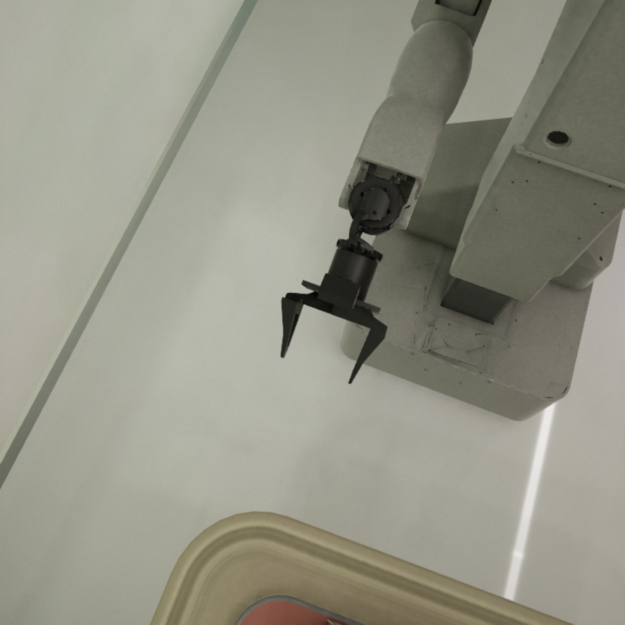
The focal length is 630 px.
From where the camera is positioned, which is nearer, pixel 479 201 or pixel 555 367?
pixel 479 201

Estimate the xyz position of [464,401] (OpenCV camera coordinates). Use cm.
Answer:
(36.1, 21.2, 150.4)

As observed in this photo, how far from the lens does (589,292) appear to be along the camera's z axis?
1425mm

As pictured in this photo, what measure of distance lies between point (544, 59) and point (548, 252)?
1.033 ft

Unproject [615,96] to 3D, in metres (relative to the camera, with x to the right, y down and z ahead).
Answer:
(0.321, -0.229, 0.670)

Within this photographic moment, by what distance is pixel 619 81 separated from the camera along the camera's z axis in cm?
65.3

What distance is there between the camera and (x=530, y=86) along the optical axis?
93.5cm

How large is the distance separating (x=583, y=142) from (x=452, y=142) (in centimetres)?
65.5

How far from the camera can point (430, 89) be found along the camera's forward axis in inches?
33.36

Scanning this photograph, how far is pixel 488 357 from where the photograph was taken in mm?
1354

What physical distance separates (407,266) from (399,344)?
7.48 inches

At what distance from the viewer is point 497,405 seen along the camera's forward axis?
4.750 feet

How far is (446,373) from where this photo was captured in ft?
4.554

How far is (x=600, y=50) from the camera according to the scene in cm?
62.9

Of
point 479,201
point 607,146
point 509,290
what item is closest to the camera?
point 607,146

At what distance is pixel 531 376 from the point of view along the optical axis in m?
1.341

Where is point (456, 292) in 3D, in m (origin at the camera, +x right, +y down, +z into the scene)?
(0.301, -0.042, 1.317)

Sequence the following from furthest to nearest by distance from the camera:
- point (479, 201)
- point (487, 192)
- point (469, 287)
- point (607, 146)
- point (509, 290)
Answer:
point (469, 287)
point (509, 290)
point (479, 201)
point (487, 192)
point (607, 146)

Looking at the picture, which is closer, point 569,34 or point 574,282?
point 569,34

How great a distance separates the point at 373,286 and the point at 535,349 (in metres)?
0.376

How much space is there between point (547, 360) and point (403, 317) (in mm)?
320

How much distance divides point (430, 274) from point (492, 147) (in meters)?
0.300

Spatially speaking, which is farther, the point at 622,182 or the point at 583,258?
the point at 583,258
